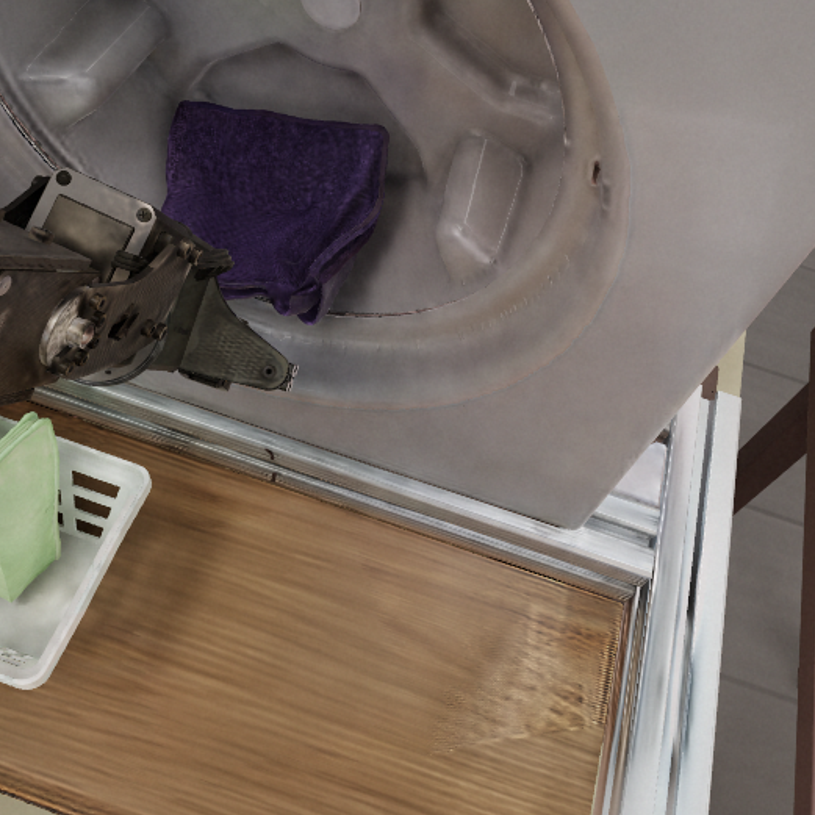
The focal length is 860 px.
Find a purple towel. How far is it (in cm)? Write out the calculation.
Location: (310, 179)
Edge pixels: (164, 201), (373, 228)
Size in the image = sqrt((373 - 164)**2 + (228 - 201)**2) = 211 px
True size ~ 9.7 cm
Depth = focal length * true size / size in the image = 860 * 9.7 / 211 = 39.5 cm
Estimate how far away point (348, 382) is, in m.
0.392
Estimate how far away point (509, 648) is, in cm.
43.5
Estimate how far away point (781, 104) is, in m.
0.214
